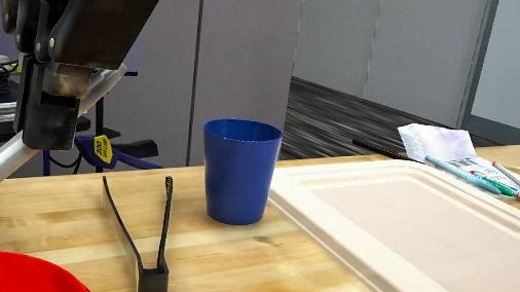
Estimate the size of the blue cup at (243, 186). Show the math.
Actual span ~ 11.8 cm
Endpoints: (243, 119), (243, 225)
Apparent span = 225 - 119 = 106 px
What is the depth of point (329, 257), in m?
0.529
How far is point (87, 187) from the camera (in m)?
0.614
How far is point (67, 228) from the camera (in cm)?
51.9
